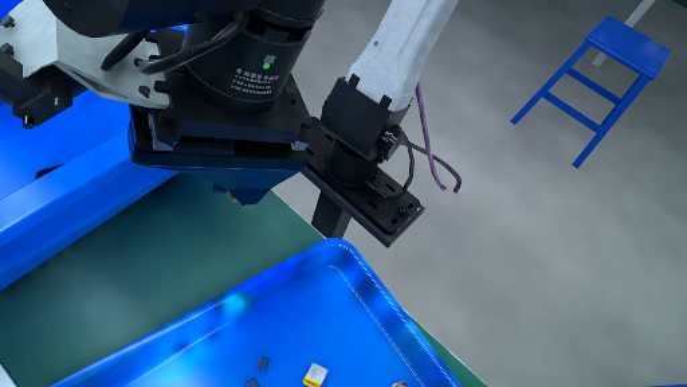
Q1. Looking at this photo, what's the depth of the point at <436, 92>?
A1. 195.3 centimeters

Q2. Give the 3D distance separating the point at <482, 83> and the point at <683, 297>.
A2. 121.2 centimeters

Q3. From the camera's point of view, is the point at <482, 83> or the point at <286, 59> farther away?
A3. the point at <482, 83>

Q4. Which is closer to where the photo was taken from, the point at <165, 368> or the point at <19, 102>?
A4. the point at <19, 102>

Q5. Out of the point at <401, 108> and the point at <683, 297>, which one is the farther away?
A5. the point at <683, 297>

